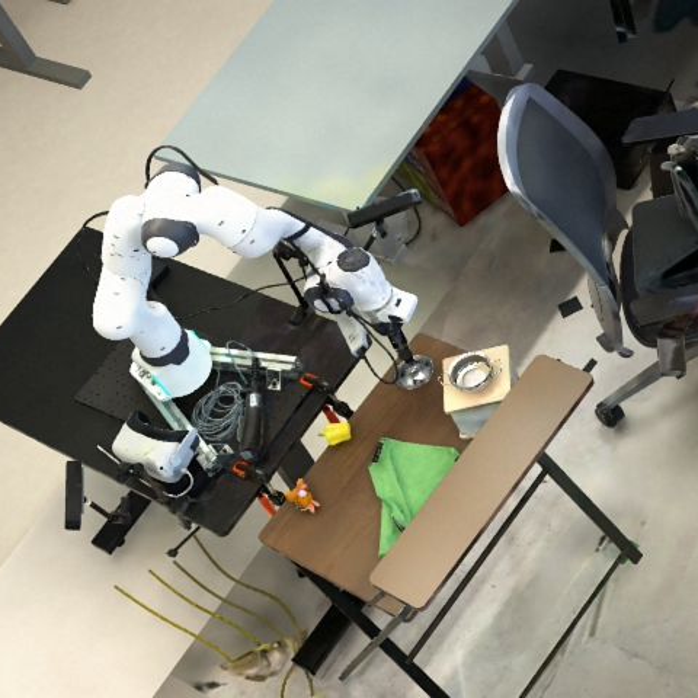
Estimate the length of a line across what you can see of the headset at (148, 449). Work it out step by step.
Physical size ≈ 18.5 cm
Opposite edges: (116, 439), (188, 463)
Size in pixels = √((188 − 116)² + (463 − 439)²) = 76 px
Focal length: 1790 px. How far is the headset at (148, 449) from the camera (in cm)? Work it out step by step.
Distance = focal length × physical size ÷ size in pixels = 1790 × 18.5 ÷ 76 = 435.7 cm
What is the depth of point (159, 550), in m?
5.091
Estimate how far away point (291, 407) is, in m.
4.159
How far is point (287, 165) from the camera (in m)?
4.718
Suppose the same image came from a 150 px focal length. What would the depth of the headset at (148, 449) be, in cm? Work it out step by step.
Distance = focal length × physical size ÷ size in pixels = 150 × 18.5 ÷ 76 = 36.5 cm
